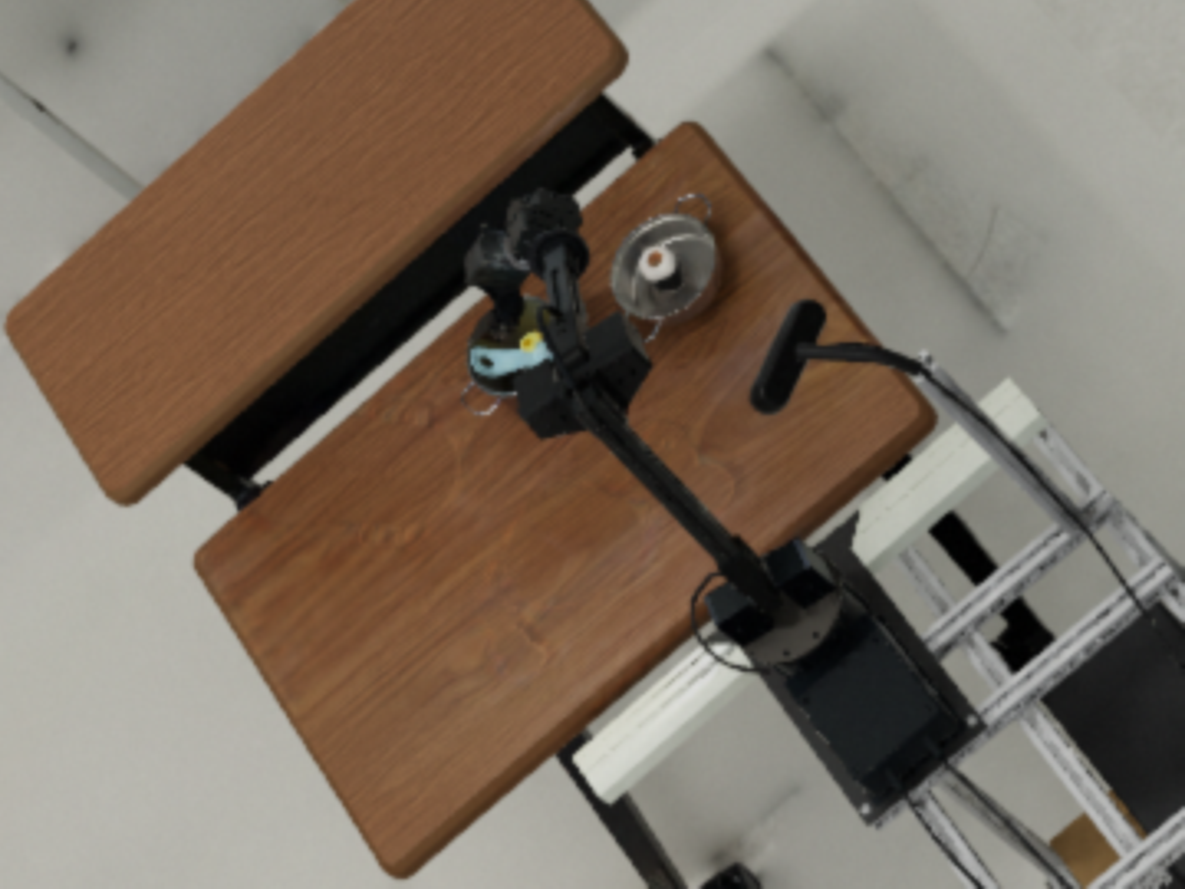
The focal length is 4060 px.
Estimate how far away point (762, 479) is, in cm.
343.7
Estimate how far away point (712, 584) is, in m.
3.421
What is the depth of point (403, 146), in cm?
361.3
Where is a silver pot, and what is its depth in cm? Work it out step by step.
Position in the image: (692, 232)
Edge pixels: (615, 301), (713, 243)
Size in the image = √((713 - 615)² + (301 - 243)²) = 114 px
True size ≈ 10.1 cm
Distance from the camera = focal length × true size / size in the image = 4060 × 10.1 / 114 = 359.7 cm
